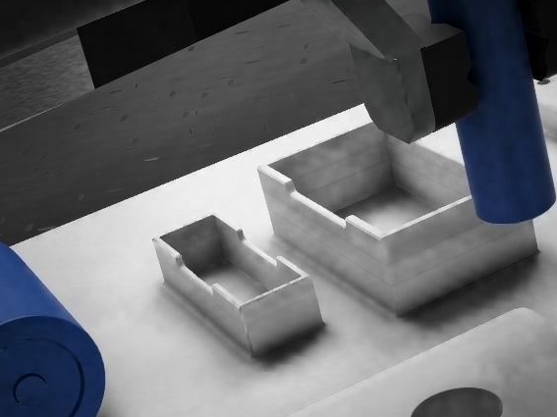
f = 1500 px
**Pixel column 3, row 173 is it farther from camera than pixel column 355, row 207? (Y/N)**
Y

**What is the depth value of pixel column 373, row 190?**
approx. 40.2 cm

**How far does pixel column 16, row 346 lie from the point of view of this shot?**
approx. 30.9 cm

